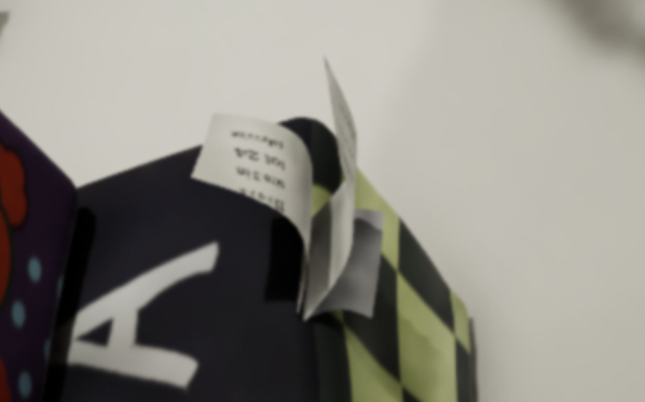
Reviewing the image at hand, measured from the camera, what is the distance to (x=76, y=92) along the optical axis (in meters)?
0.454

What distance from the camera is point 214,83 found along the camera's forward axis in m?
0.427

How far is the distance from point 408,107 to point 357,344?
0.121 m

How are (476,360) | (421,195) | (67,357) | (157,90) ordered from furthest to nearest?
1. (157,90)
2. (421,195)
3. (476,360)
4. (67,357)

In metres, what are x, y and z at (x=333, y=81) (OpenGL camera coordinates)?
(0.002, 0.019, -0.246)

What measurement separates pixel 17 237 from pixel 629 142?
0.146m

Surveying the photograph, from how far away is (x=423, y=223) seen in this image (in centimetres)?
36.7

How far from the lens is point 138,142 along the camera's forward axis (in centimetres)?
43.0

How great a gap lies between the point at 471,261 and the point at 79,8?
176 millimetres

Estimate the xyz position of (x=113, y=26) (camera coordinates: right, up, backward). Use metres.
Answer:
(-0.062, 0.052, -0.462)

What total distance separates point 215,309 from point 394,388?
1.55 inches

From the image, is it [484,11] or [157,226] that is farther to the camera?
[484,11]

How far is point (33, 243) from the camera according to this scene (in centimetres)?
27.6

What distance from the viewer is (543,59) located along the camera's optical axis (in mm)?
376

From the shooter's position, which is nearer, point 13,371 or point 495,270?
point 13,371

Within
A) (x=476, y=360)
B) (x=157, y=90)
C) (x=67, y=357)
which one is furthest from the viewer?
(x=157, y=90)

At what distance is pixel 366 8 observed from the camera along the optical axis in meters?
0.414

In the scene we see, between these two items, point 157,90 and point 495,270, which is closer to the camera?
point 495,270

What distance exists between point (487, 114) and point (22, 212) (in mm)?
138

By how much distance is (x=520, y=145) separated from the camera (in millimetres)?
365

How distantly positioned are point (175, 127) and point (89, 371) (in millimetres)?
155

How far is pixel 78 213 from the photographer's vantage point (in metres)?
0.305

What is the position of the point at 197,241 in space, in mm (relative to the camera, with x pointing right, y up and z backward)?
(-23, -7, -284)
